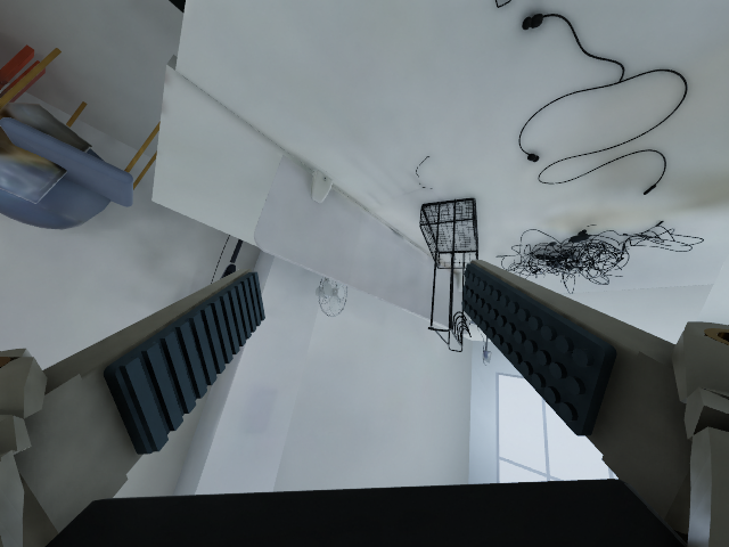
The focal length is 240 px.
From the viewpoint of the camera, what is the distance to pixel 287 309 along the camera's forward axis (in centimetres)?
193.3

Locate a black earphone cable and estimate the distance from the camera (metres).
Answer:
[532,158], 0.401 metres

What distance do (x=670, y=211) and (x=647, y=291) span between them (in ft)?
1.563

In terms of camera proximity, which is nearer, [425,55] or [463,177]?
[425,55]

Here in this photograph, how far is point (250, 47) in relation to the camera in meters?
0.332

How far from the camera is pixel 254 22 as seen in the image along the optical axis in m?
0.305

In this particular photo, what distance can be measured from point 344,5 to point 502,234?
0.556 m

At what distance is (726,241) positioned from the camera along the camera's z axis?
1.675 feet

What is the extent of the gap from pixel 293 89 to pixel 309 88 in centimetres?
2.7

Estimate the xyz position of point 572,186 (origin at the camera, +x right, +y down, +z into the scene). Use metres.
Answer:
(0.384, -0.161, 0.451)

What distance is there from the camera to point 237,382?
1.626 m

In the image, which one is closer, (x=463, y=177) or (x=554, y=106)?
(x=554, y=106)

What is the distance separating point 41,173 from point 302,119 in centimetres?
161.0

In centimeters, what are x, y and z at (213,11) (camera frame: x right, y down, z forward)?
(-18.8, -32.5, 30.3)

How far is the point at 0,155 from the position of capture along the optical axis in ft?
3.545

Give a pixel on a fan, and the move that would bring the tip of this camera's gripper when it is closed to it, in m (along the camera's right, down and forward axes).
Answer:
(338, 294), offset (-0.199, 0.162, 1.797)

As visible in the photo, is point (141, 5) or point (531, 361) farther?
point (141, 5)

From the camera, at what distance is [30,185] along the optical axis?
1.150 meters

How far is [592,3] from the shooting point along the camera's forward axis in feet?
0.795

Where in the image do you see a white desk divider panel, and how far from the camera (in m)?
[353, 238], 0.587 m
